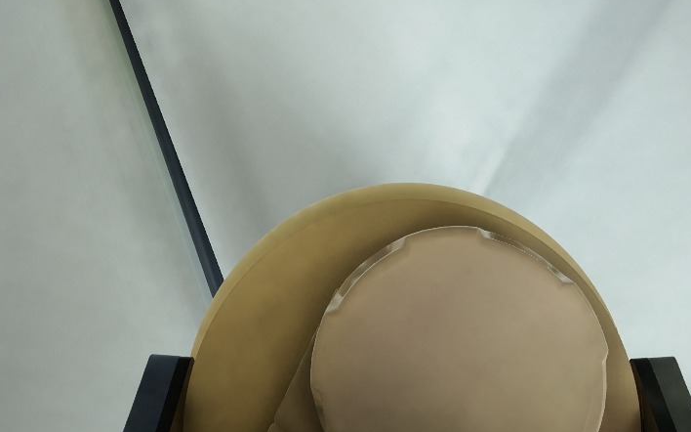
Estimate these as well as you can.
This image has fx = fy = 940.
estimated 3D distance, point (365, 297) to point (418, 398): 1.4 cm
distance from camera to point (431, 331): 11.7 cm
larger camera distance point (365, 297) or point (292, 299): Point (292, 299)
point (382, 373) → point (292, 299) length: 2.9 cm
